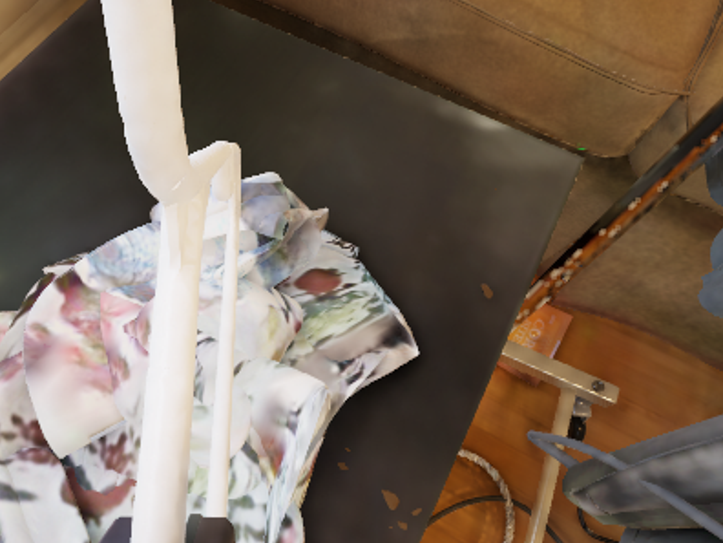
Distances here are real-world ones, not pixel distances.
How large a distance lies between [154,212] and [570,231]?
2.119 ft

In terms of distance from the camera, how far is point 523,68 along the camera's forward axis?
65.4 centimetres

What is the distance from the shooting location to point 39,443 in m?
0.36

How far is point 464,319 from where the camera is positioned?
1.601 feet

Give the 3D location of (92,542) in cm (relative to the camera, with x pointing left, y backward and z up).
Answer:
(17.5, -34.3, -17.3)

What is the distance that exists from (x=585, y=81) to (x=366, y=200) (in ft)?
0.96

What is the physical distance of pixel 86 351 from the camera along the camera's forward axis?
0.37 m

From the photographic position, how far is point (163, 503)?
0.07m

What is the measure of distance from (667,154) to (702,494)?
9.64 inches

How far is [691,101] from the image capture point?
633mm

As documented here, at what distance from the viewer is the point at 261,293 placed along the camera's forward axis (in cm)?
42.1

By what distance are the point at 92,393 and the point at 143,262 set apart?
0.10 meters

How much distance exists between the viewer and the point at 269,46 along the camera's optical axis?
0.59 meters

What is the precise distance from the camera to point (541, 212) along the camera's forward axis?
54.3 cm

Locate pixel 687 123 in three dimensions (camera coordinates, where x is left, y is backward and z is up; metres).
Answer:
(-0.318, -0.627, 0.152)

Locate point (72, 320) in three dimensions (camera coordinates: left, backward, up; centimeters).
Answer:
(20.3, -36.2, -3.4)
